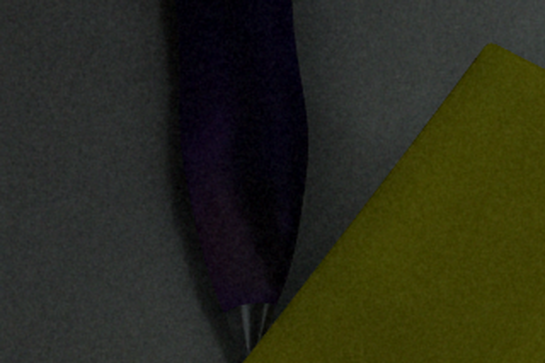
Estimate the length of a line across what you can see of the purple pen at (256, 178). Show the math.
Physical span ≈ 1.5 cm
Opposite edges: (185, 180), (306, 177)
Span in pixels = √((306 − 185)² + (180 − 177)²) = 121 px
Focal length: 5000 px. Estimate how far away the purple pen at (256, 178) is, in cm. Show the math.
Distance = focal length × physical span ÷ span in pixels = 5000 × 1.5 ÷ 121 = 62.0 cm
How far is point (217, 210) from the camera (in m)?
0.600
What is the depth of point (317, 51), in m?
0.622
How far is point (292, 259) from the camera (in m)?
0.599
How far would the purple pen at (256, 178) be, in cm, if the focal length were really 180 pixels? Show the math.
Distance = focal length × physical span ÷ span in pixels = 180 × 1.5 ÷ 121 = 2.2 cm
